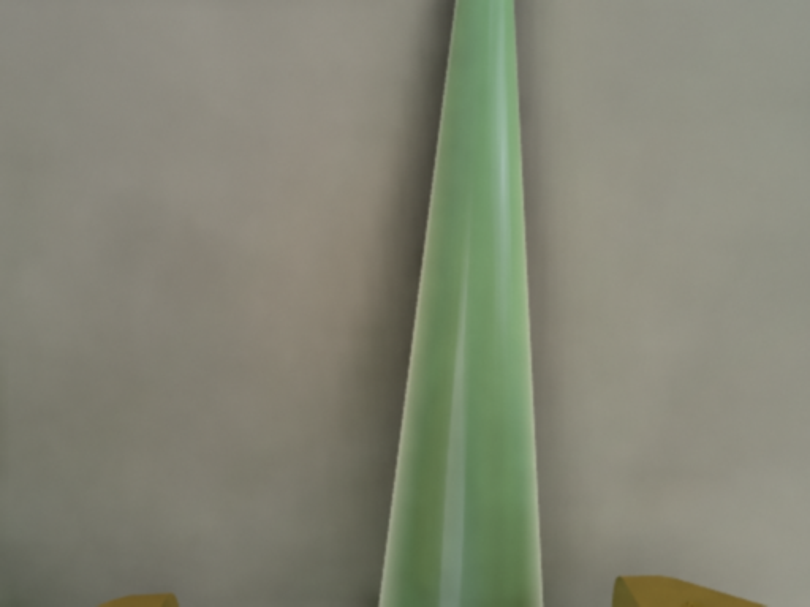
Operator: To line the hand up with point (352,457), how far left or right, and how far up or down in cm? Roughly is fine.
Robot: left: 0 cm, up: 1 cm
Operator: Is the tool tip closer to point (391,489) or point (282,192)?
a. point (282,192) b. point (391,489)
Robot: b. point (391,489)
